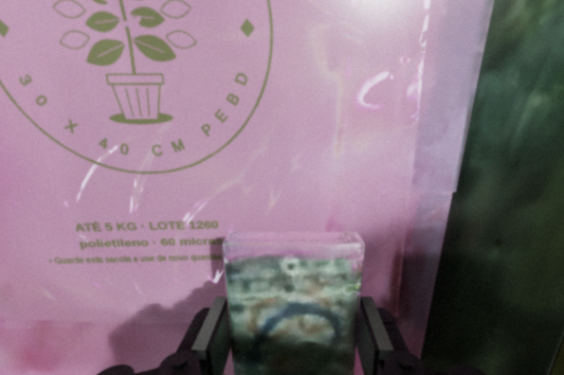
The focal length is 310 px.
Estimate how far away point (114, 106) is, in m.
0.177
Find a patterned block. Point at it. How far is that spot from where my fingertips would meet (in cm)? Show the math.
Where the fingertips would meet: at (293, 320), depth ≈ 14.3 cm
Patterned block: at (267, 288), depth ≈ 12.8 cm
Forward = object depth − fingertip depth = 12.8 − 14.3 = -1.5 cm
Right of the fingertips ≈ -1.0 cm
Down from the fingertips ≈ -1.6 cm
Total distance = √(forward² + right² + down²) = √((-1.5)² + (-1.0)² + (-1.6)²) = 2.4 cm
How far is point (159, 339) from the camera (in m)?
0.233
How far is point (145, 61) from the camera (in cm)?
17.1
